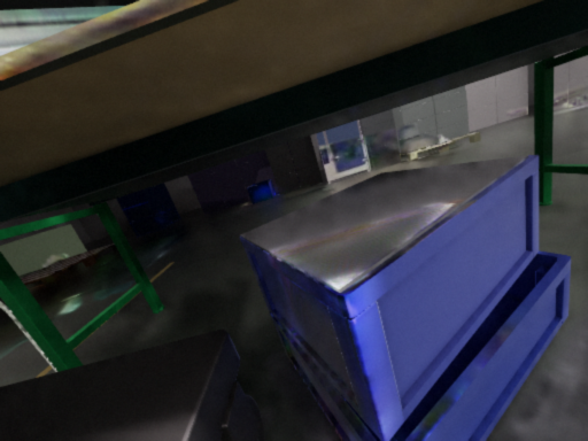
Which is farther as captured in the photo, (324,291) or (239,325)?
(239,325)

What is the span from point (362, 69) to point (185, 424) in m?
0.698

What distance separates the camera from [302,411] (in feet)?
1.658

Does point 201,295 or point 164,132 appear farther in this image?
point 201,295

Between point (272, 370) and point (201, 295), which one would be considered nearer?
point (272, 370)

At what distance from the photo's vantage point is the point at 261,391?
582 mm

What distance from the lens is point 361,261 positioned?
268mm

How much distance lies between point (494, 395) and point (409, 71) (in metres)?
0.672

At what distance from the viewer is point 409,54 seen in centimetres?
48.3

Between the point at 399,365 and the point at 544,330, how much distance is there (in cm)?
46.4

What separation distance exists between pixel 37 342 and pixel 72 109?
0.843 meters

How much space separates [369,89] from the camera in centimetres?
50.1

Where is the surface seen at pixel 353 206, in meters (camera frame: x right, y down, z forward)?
(0.136, -0.033, 0.502)

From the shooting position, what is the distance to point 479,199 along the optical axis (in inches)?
13.62

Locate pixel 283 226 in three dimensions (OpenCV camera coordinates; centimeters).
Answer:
(-2.6, 1.5, 51.4)

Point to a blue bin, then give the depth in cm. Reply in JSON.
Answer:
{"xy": [343, 337], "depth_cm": 25.9}

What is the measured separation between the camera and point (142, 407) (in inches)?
12.38

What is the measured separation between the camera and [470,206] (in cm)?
33.3
